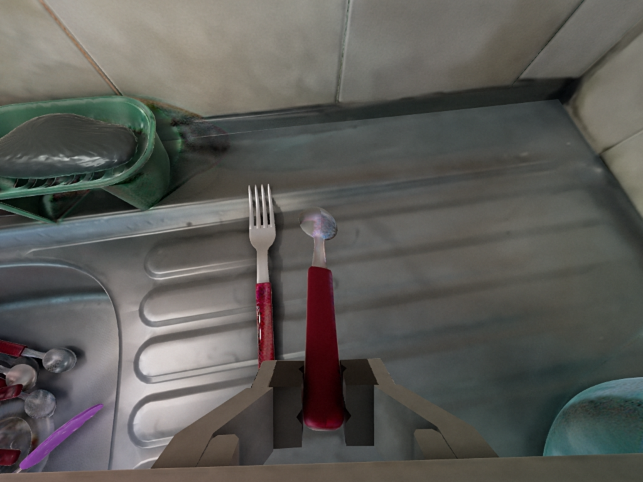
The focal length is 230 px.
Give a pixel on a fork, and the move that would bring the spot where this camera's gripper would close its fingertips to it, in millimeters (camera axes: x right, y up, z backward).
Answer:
(259, 240), offset (-59, 51, -129)

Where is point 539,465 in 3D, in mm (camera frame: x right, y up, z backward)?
(32, -33, -33)

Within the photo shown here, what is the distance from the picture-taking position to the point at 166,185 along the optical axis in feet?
0.727

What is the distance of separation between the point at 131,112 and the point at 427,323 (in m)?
0.320

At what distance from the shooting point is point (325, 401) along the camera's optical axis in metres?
0.068

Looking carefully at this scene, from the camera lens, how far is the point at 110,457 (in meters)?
0.170

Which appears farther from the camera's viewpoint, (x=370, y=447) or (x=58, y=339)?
(x=58, y=339)

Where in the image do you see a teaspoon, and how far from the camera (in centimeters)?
(318, 396), 6.8 centimeters

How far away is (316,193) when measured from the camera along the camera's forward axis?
0.750 feet

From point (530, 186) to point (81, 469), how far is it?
1.903 feet

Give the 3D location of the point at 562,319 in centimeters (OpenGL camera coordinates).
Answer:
(21.4, -6.9, -20.0)

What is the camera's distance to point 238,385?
0.598 feet

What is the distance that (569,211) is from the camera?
0.233 metres

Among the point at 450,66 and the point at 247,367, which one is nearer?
the point at 247,367

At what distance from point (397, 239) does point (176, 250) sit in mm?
215

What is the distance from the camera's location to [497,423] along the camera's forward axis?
0.174 metres

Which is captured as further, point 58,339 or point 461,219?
point 58,339

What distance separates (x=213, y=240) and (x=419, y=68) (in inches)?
10.21

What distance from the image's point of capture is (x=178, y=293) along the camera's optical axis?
0.673 feet
